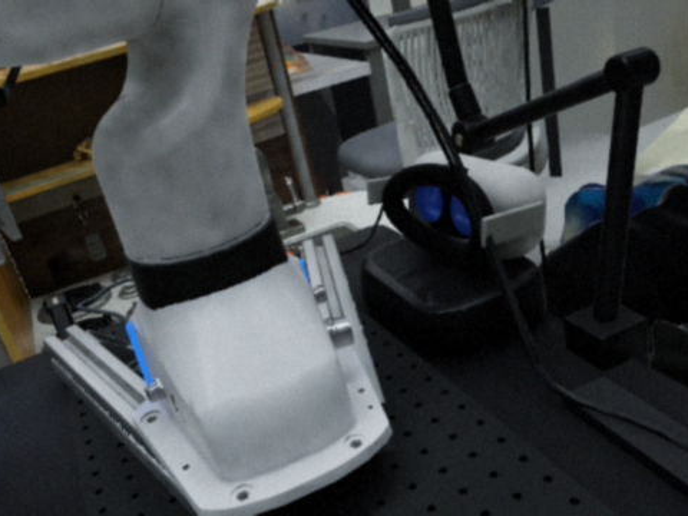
(1) How far is the surface at (75, 115) away from the headset @ (506, 204)? Report lengths in mm. Tell me briefly.
Solution: Between the surface at (75, 115) and the headset @ (506, 204), the distance is 885 mm.
(2) From where the camera is, is the surface at (75, 115) the more distant one compared to the headset @ (506, 204)?
Solution: yes
(3) Would you say the surface at (277, 182) lies more than 600 mm from where the camera is?
Solution: yes
